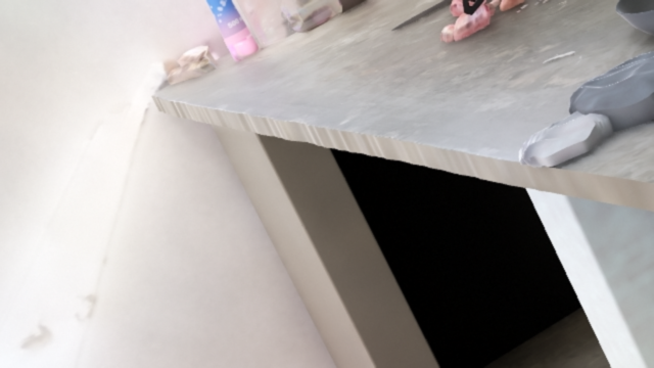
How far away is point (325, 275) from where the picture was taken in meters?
4.222

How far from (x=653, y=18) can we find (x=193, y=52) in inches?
71.17

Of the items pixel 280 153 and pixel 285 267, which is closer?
pixel 280 153

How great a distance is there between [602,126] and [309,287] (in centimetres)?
205.2

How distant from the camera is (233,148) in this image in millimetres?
4381

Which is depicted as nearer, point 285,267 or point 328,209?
point 328,209

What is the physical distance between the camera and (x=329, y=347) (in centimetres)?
455.3

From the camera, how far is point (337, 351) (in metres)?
4.498

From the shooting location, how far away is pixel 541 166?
245.0 centimetres

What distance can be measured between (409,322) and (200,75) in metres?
0.702

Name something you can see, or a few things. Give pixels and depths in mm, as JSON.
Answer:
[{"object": "long meat chunk", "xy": [467, 20], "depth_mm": 3385}]

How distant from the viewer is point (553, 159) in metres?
2.413

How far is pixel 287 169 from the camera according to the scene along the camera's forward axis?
4154mm

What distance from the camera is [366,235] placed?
422.2 centimetres

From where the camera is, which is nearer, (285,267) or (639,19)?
(639,19)

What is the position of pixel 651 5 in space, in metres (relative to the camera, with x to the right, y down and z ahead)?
(0.468, -0.257, 2.875)

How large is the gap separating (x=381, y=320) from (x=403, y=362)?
0.105 m

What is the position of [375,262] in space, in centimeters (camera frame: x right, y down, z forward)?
(10.3, 16.6, 423.3)
